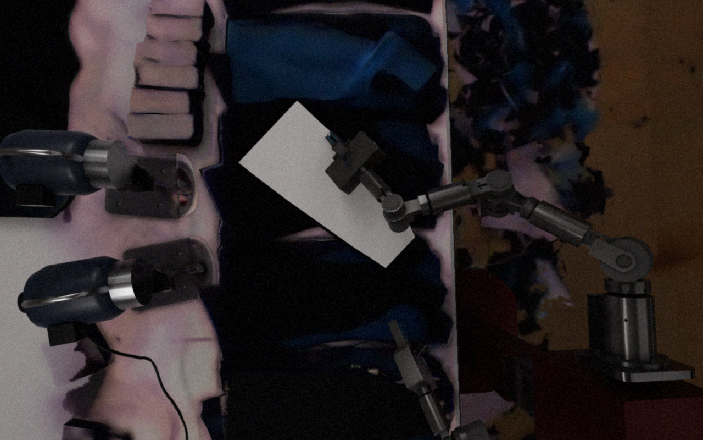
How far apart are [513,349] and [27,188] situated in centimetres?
123.1

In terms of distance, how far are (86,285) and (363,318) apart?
27.58 inches

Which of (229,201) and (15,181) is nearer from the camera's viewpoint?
(15,181)

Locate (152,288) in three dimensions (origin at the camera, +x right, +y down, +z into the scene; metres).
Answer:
(-0.408, 0.141, 0.825)

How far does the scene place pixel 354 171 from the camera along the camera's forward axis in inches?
39.82

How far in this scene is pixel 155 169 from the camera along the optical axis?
116.2 cm

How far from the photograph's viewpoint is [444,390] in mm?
1185

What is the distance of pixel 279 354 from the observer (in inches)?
45.53

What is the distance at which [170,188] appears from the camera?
45.75 inches

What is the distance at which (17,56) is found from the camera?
43.60 inches

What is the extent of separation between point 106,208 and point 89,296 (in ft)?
1.793

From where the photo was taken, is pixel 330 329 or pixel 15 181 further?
pixel 330 329

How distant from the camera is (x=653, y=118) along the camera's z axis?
84.36 inches

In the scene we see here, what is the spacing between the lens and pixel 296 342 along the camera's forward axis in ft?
3.799

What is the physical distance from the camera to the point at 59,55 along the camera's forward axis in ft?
3.664

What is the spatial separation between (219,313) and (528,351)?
0.897m

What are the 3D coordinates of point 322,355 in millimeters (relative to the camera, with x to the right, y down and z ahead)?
(-85, 391, 1159)

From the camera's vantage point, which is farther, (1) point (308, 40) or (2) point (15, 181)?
(1) point (308, 40)

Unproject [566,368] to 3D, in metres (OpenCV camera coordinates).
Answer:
(0.442, 0.305, 0.825)

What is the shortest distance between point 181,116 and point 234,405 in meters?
0.811

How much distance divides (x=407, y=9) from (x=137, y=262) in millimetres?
1054
